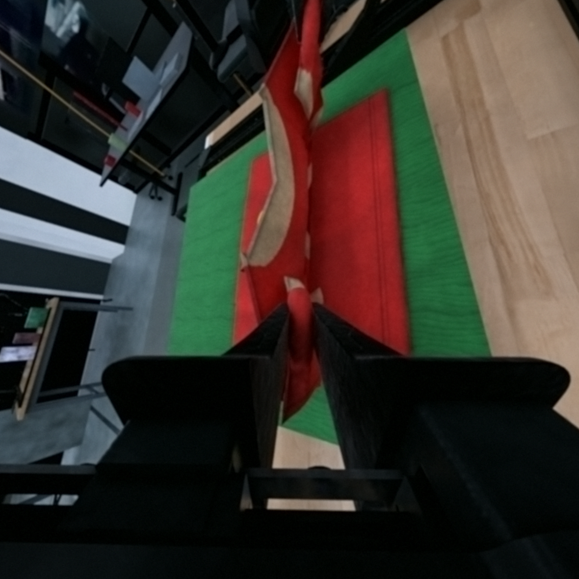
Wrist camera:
Looking at this photo, what's the depth of the board at 438,274 in centimetres?
Answer:
I'd say 15.5 centimetres.
is the spot at pixel 355,106 further away than 50 centimetres from cam
Return a boolean.
Answer:
False
For this image, is the camera closer to the spot at pixel 402,269 or not, when compared with the spot at pixel 548,27? Return a boolean.
Answer:
True
What's the distance between the spot at pixel 342,147 and the spot at pixel 355,106 in centimetres?
Answer:
~5.3 centimetres
What distance separates the spot at pixel 577,92 from the camera in centimetres?
Answer:
The depth is 20.3 centimetres.
The spot at pixel 391,228 closer than 10 centimetres to the lens? Return a boolean.
Answer:
False
